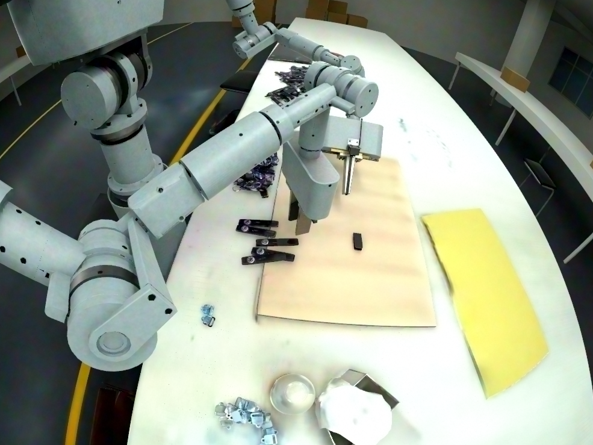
**Which one is deeper in the image, the yellow rectangular sheet at <489, 307> or the spot at pixel <133, 290>?**
The yellow rectangular sheet at <489, 307>

**Is the spot at pixel <289, 333> nearer than 30 cm to the camera or not? Answer yes or no.**
No

**Report the point-to-point distance between the spot at pixel <127, 423> and the black strap at <275, 258>.**
101 cm

**Checking: how far is the black strap at <275, 258> from my camera right now?**
56 cm

